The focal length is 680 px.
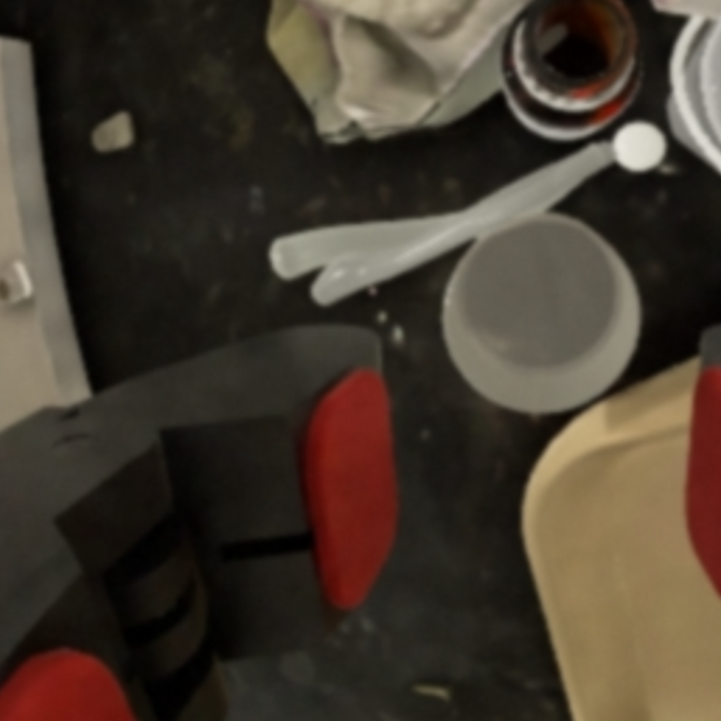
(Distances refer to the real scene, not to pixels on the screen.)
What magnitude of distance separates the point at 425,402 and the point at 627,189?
8.7 centimetres

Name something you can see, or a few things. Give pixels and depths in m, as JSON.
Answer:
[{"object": "clear measuring cup", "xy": [551, 312], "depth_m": 0.154}]

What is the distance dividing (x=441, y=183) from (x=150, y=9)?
11.2cm

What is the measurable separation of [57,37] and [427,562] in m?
0.218

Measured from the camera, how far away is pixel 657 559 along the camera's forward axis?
197 millimetres

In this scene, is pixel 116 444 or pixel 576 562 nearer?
pixel 116 444

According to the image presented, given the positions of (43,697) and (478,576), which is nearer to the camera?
(43,697)

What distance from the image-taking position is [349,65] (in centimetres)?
14.5

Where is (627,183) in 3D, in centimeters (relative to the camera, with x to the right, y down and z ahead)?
(7.3, -4.9, 17.4)

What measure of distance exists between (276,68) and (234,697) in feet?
0.779

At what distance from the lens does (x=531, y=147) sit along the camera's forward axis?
0.178 metres

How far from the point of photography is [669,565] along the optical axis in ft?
0.645

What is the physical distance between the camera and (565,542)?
18.9 cm

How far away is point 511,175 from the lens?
18.1 cm

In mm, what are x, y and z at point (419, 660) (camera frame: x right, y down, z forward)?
(17, 110, 235)

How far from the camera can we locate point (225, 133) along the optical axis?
7.81 inches

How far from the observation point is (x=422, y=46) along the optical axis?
13.9 centimetres

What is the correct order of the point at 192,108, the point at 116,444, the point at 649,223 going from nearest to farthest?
the point at 116,444, the point at 649,223, the point at 192,108
